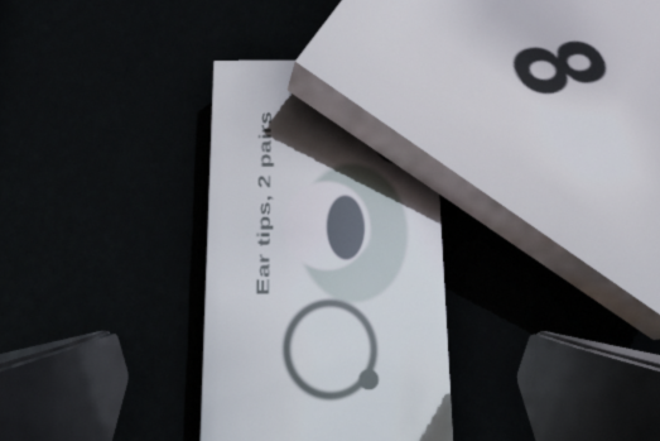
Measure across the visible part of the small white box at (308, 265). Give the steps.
Real size ≈ 4.9 cm
Edges: (206, 265), (442, 265)
Size in pixels = 442 − 206 = 236 px
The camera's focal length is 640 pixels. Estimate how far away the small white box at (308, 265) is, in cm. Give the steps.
Depth = focal length × real size ÷ size in pixels = 640 × 4.9 ÷ 236 = 13.3 cm
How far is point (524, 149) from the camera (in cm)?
12.7
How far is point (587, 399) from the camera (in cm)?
8.4
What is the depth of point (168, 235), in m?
0.149
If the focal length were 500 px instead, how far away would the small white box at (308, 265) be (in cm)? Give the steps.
Depth = focal length × real size ÷ size in pixels = 500 × 4.9 ÷ 236 = 10.4 cm
